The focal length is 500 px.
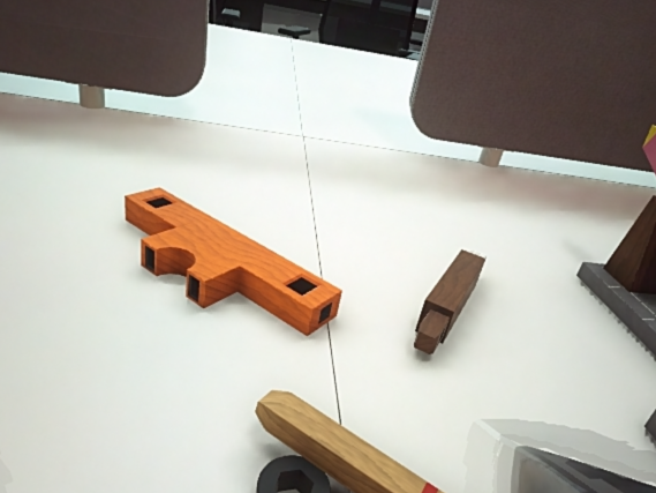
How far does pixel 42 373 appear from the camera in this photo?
0.190 m

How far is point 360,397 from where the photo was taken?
0.207m

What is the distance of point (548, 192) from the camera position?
48.5 centimetres

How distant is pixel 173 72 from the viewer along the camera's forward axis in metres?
0.456

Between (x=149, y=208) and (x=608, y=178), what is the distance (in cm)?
50.9

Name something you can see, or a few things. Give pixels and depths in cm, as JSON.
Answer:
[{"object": "beam", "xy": [283, 289], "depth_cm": 23.6}, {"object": "bar", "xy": [288, 415], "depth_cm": 16.5}, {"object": "post", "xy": [467, 275], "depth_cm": 27.0}]

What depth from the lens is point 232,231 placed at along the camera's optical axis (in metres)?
0.276

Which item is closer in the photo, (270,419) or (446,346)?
(270,419)

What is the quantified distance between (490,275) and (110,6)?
377mm

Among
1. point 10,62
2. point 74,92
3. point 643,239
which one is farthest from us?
point 74,92

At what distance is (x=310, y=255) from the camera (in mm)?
301

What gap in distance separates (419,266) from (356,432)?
14.3cm

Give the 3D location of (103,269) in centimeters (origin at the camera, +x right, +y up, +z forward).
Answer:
(-11.3, -1.2, 25.3)

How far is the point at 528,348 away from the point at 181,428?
0.174 metres

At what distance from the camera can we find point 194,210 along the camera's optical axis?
0.949ft

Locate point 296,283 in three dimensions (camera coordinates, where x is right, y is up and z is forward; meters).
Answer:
(-0.015, -0.018, 0.249)

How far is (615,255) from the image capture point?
1.041 feet

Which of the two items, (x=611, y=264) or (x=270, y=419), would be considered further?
(x=611, y=264)
